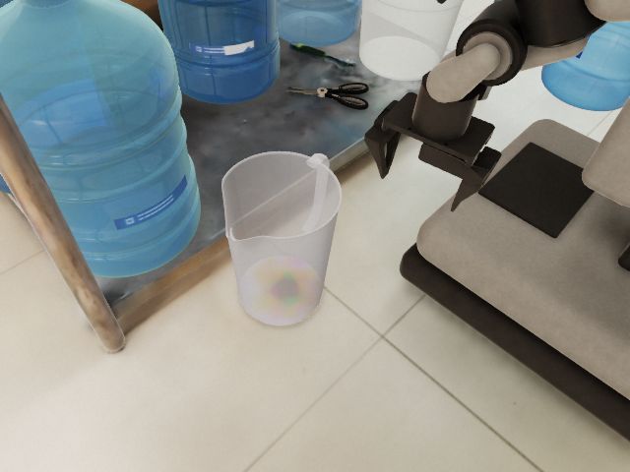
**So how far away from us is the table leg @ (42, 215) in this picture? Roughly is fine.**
It's about 0.58 m away.

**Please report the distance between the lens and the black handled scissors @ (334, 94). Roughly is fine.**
Approximately 1.19 m.

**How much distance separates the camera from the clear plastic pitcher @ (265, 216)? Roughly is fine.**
Its depth is about 0.89 m.

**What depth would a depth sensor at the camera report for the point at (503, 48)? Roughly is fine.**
That's 0.39 m.

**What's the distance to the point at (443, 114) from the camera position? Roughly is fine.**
Roughly 0.47 m.

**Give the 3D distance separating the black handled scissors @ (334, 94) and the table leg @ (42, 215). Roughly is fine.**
Around 0.78 m, point to point.

